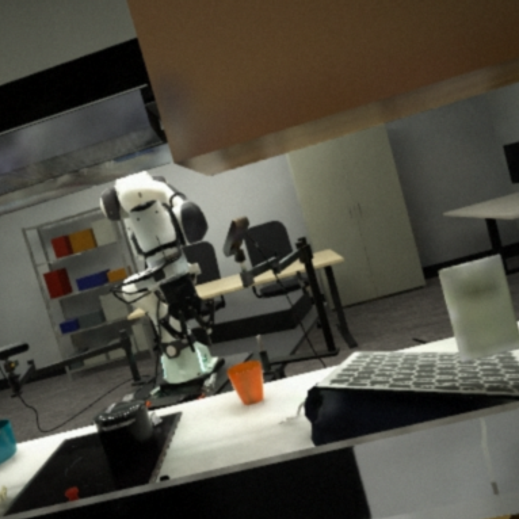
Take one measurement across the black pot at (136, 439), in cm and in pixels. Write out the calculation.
Real span ≈ 10.9 cm
Opposite edges: (101, 443), (151, 421)
Apparent span = √((151 - 101)² + (443 - 421)²) = 55 px
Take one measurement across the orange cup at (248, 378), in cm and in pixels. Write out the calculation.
Real span ≈ 10.0 cm
Opposite edges: (240, 363), (260, 401)
Apparent span = √((260 - 240)² + (401 - 363)²) = 43 px
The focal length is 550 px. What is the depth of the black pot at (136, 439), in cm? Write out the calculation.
Distance = focal length · real span / apparent span = 550 · 10.9 / 55 = 109.0 cm
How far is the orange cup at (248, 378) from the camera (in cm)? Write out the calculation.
Distance = focal length · real span / apparent span = 550 · 10.0 / 43 = 127.9 cm
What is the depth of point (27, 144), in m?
0.671
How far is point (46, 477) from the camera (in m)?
1.112
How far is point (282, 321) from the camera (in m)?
2.336
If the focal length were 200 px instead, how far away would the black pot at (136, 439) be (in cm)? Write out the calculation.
Distance = focal length · real span / apparent span = 200 · 10.9 / 55 = 39.6 cm
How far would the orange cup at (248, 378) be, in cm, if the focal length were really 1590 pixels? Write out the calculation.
Distance = focal length · real span / apparent span = 1590 · 10.0 / 43 = 369.8 cm
